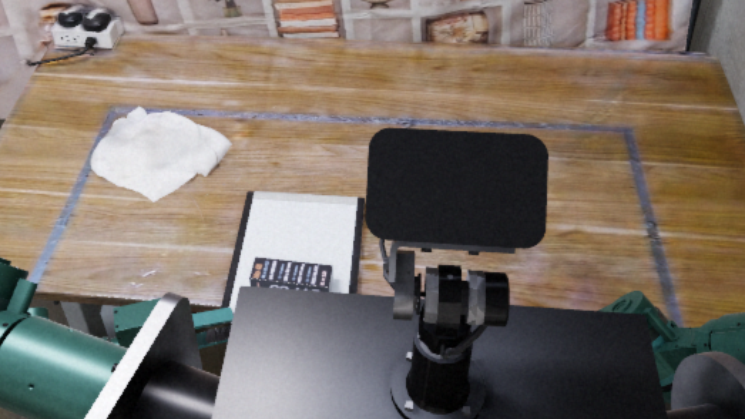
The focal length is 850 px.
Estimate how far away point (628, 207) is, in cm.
150.5
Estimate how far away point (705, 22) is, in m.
1.909
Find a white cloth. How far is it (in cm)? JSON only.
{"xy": [150, 163], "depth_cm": 163.5}
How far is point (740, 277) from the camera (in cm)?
138.3
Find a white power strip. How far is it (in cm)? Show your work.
Position in the image: (97, 37)
Edges: (66, 11), (75, 56)
Size in pixels = √((75 − 66)² + (56 − 11)²) = 46 px
Physical size ≈ 10.9 cm
Depth = focal length × physical size ÷ size in pixels = 850 × 10.9 ÷ 46 = 201.4 cm
